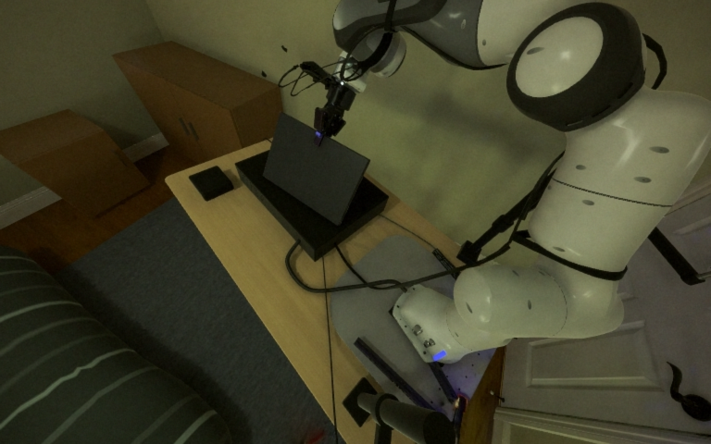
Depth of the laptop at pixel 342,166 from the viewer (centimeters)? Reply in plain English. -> In this image, the depth of the laptop at pixel 342,166 is roughly 65.7 cm.
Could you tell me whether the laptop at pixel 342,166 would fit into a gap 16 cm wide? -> No
